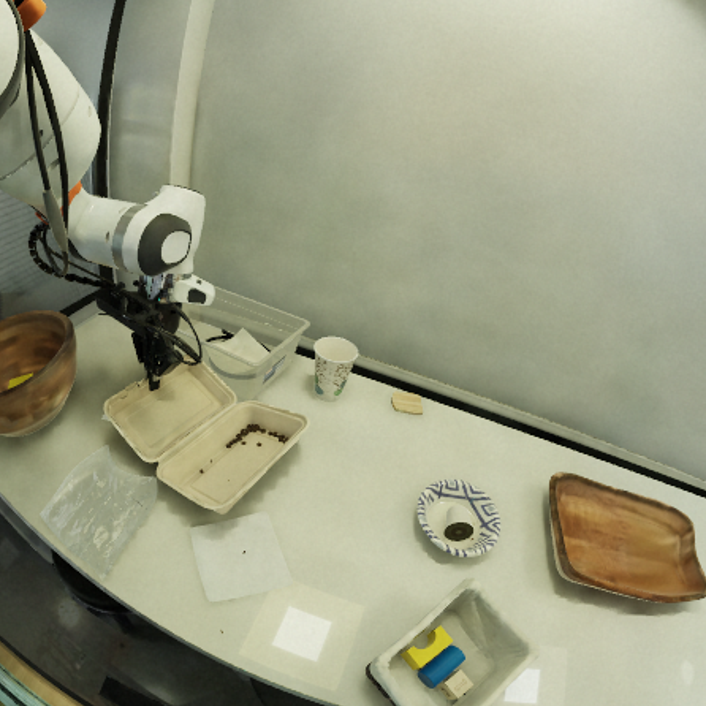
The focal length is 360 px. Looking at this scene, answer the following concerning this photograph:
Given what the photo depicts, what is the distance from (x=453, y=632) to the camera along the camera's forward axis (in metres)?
0.39

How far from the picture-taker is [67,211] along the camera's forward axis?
0.21 m

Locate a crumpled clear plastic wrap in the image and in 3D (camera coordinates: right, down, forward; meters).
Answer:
(114, 502), at (-0.353, 0.214, 0.423)

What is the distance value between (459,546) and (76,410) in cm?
76.3

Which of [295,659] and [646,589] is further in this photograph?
[646,589]

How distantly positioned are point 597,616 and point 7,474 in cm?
108.2

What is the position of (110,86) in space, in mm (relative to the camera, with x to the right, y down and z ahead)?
(-611, -707, 611)

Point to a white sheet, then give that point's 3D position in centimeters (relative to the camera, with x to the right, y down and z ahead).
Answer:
(228,554), at (-17.6, 28.3, 43.7)

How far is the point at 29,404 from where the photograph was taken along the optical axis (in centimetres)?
43.0

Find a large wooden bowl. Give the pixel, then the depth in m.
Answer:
(54, 344), 0.603 m

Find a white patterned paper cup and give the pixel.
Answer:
[328,355]

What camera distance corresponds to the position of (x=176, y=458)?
51.3 cm

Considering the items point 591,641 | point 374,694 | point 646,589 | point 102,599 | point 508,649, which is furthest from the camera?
point 102,599

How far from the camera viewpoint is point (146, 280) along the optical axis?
1.604ft

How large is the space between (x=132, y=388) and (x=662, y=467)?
138.4cm

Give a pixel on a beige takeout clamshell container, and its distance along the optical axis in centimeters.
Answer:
(159, 426), 55.9 centimeters

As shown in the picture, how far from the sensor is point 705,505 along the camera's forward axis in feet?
2.16

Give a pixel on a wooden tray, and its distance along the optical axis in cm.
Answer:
[600,540], 53.7 cm

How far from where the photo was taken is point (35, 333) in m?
0.59

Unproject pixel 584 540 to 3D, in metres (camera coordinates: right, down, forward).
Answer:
(0.454, 0.351, 0.535)

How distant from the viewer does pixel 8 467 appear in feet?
1.39

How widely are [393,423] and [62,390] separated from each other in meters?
0.66
